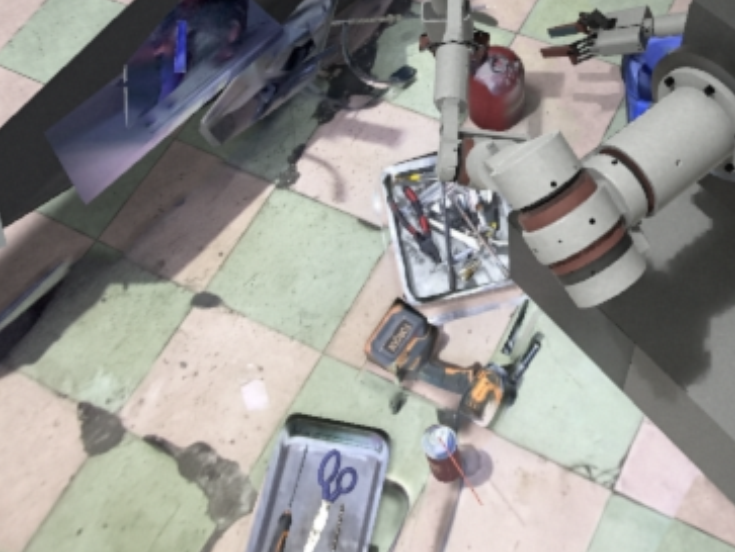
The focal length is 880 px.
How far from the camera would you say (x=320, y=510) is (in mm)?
1558

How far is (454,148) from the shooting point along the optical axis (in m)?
1.247

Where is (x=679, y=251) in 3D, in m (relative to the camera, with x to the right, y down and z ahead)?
(0.459, -0.036, 1.268)

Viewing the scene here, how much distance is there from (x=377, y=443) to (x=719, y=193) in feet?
2.594

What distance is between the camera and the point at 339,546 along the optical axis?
5.035 feet

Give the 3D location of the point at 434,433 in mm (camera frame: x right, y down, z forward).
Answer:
(107, 251, 1400)

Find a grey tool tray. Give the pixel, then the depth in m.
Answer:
(412, 276), 1.757 m

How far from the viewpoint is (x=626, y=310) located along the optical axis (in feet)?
4.065

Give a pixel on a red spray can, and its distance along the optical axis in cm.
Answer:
(438, 441), 140.8 cm

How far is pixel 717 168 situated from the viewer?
3.149 feet

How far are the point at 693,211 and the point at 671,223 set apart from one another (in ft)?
0.132

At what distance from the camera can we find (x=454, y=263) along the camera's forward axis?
1.742 meters

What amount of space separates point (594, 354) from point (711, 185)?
1.304ft

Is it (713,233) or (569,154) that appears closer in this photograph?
(569,154)

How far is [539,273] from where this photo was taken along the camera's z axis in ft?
4.485

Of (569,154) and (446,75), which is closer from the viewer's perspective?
(569,154)

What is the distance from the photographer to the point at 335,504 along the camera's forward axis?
1570 millimetres

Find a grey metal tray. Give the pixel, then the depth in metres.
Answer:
(353,437), 1.618 metres

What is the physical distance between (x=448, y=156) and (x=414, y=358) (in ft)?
1.621

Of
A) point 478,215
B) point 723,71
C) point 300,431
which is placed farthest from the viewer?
point 478,215

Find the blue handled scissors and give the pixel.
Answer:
(322,514)
